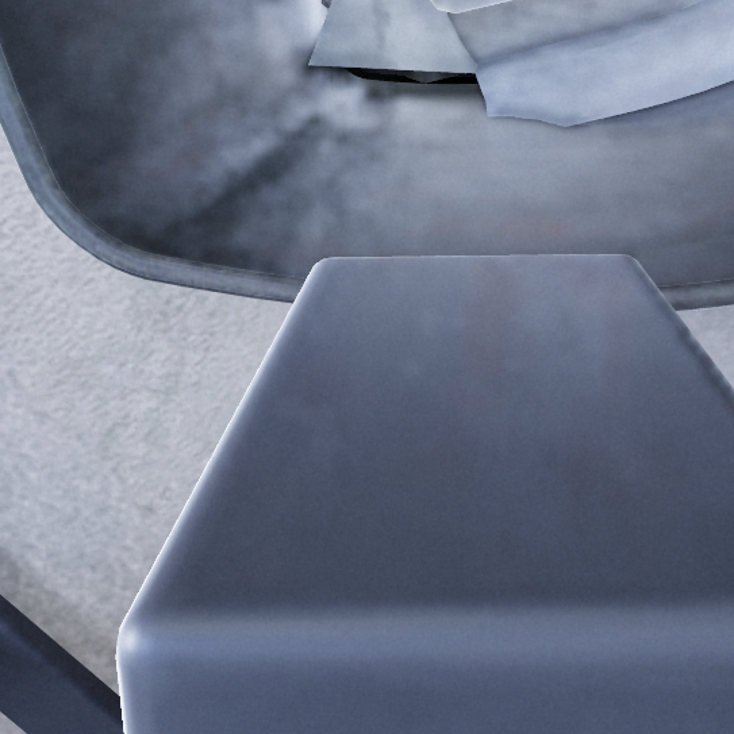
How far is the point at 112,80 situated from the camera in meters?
0.35

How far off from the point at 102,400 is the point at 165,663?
872mm

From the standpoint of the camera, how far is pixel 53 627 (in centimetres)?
101.6

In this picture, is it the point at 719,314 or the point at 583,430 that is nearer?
the point at 583,430

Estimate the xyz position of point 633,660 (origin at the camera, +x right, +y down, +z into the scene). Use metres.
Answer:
(0.024, 0.026, 0.092)

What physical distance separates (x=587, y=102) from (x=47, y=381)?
0.58 meters

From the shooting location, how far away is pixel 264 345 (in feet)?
3.00

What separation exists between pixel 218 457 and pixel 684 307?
19.1cm

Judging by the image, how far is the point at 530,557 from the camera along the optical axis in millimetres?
102

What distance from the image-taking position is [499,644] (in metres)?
0.09

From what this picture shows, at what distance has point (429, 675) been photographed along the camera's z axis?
9.4cm

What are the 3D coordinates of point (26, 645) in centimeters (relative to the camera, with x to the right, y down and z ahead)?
(-29.1, 23.8, 92.8)

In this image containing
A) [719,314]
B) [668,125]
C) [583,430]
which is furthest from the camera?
[719,314]

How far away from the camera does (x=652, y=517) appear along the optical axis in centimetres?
10.8

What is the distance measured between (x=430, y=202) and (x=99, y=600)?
0.73 m

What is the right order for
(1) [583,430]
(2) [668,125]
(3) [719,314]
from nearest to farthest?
(1) [583,430]
(2) [668,125]
(3) [719,314]

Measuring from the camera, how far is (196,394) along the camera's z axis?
3.057 feet

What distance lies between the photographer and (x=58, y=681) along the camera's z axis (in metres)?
0.94

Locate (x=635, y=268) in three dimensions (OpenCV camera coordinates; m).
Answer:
(0.057, -0.021, 0.209)

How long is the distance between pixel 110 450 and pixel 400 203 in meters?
0.64

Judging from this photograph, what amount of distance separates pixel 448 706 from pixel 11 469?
0.94 metres

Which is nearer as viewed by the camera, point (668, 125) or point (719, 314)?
point (668, 125)
